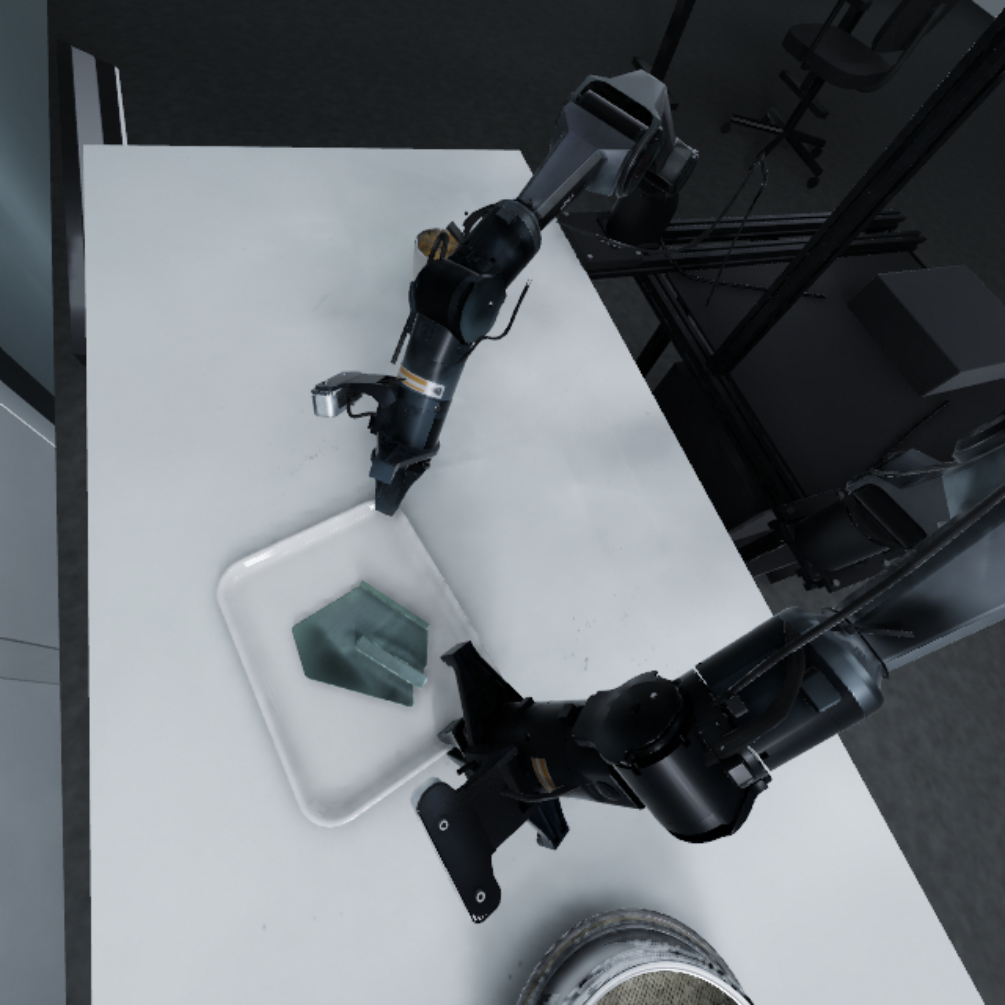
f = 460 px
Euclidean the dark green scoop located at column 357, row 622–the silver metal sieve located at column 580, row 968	321 millimetres
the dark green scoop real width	126 millimetres
